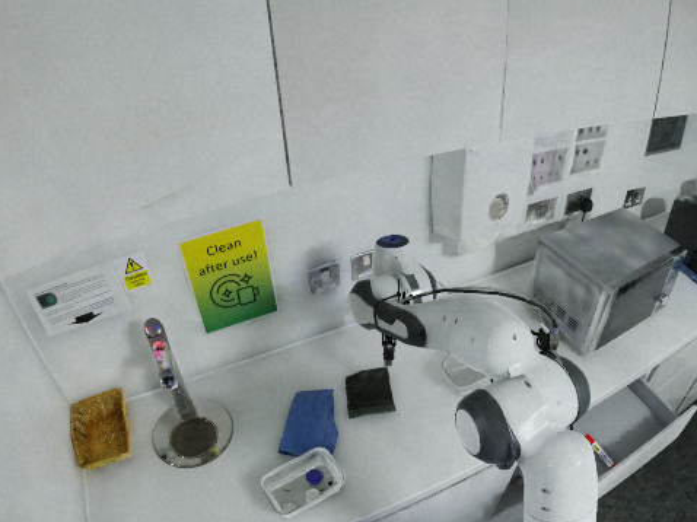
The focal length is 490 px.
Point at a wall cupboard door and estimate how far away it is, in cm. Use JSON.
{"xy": [51, 57], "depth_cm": 54.1}
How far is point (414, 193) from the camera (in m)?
1.263
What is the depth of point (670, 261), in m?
1.177
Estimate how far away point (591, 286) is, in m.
1.151
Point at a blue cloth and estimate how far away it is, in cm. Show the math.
Pixel: (315, 426)
Edges: (285, 422), (335, 422)
Size in pixels = 335 - 285 = 50 px
True size ≈ 12.3 cm
Depth = focal length × true size / size in pixels = 490 × 12.3 / 50 = 120.5 cm
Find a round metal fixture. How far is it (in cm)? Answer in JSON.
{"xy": [200, 436], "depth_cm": 121.1}
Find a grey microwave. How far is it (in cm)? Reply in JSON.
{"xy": [620, 277], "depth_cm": 112.5}
